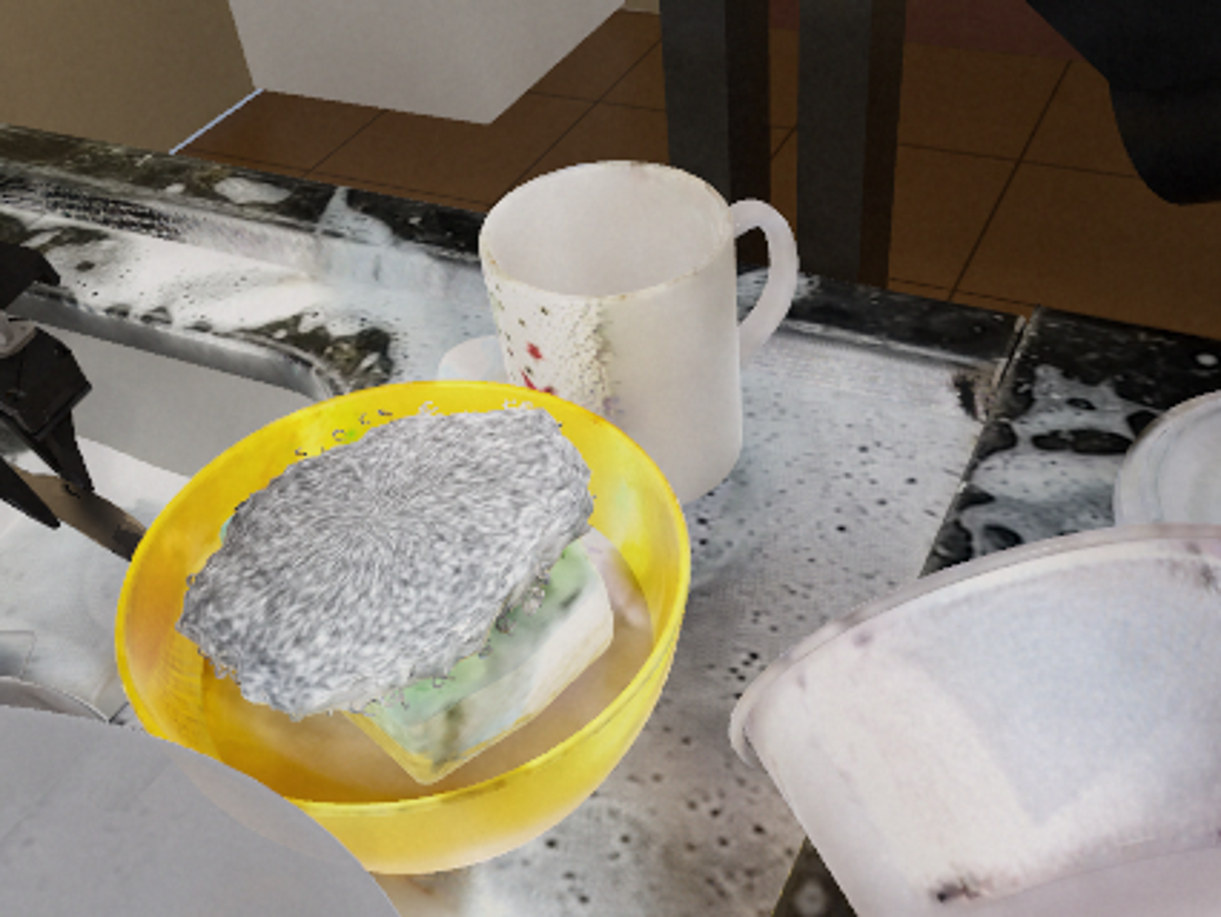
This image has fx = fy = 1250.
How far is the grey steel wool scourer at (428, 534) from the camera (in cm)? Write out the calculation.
Real span ≈ 9.7 cm
Edge pixels: (215, 672), (570, 443)
Span in the image = sqrt((570 - 215)^2 + (672 - 443)^2) = 422 px
Depth = focal length * real span / span in the image = 1250 * 9.7 / 422 = 28.7 cm
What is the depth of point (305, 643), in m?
0.276
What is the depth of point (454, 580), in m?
0.279
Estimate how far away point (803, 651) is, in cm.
23.8
